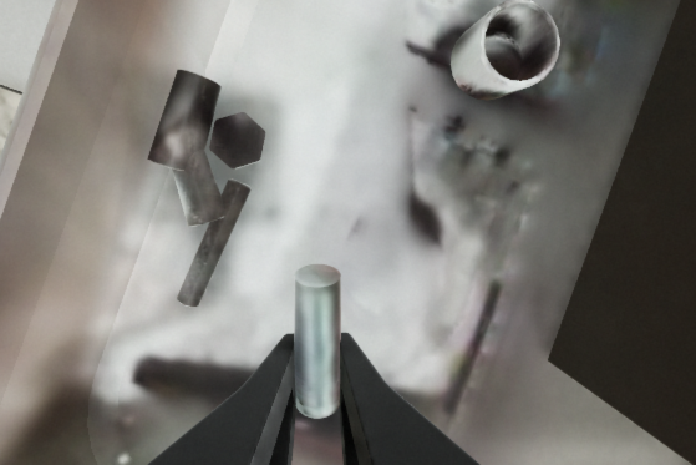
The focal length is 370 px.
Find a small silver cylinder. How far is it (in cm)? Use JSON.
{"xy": [308, 314], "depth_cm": 9.1}
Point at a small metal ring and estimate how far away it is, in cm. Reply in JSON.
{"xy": [503, 64], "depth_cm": 13.0}
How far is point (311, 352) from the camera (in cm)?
9.4
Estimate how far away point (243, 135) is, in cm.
11.7
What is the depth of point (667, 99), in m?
0.126
